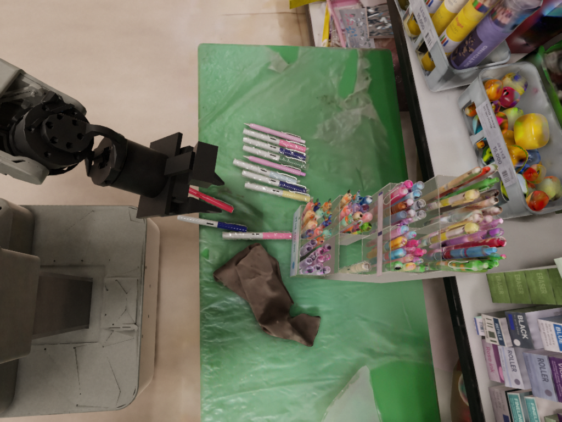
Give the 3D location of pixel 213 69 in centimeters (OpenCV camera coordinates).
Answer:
(-15.0, -31.2, 82.9)

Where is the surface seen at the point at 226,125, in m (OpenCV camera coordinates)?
(-0.117, -0.183, 0.804)

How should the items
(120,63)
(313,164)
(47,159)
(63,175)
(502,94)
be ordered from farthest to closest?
(120,63), (63,175), (313,164), (502,94), (47,159)

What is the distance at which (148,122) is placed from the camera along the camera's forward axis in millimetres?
1305

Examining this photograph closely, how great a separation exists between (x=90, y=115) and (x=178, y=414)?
100.4 centimetres

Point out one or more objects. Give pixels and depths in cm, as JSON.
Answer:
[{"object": "grey pencil tube basket", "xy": [455, 77], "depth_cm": 64.4}, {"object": "brown cloth", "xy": [251, 266], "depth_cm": 71.1}, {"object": "green box", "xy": [521, 295], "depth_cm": 56.0}]

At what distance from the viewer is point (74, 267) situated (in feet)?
3.116

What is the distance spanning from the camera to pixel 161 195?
0.444 meters

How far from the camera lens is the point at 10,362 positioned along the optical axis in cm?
85.3

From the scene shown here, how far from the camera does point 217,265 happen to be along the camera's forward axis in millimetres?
736

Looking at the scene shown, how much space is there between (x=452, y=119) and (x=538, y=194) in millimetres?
191

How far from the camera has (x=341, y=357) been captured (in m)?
0.728

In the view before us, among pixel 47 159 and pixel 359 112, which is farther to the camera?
pixel 359 112

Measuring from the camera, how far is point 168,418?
1.110 m

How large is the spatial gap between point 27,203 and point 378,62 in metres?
1.129

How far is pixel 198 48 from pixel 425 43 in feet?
1.557

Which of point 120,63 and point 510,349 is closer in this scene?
point 510,349

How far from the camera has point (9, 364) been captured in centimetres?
84.8
